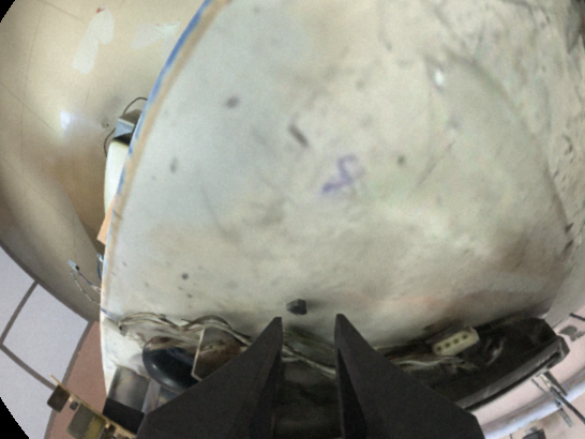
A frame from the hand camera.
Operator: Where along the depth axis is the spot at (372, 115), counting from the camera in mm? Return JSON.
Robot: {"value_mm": 62}
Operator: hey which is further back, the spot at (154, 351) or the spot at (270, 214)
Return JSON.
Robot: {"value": "spot at (154, 351)"}
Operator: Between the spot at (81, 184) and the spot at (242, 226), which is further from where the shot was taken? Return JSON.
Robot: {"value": "spot at (81, 184)"}
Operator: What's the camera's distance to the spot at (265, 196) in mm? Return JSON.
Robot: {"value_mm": 80}
